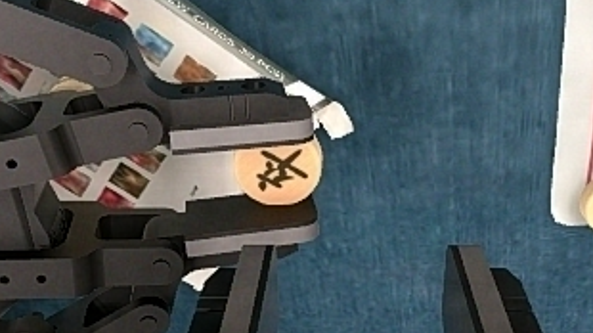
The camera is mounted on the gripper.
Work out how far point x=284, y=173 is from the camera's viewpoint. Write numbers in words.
twenty centimetres
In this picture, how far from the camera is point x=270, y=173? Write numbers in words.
twenty centimetres
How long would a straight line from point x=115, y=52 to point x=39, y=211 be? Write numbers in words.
five centimetres
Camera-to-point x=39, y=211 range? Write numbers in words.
nineteen centimetres
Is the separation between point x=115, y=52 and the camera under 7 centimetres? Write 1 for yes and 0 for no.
0
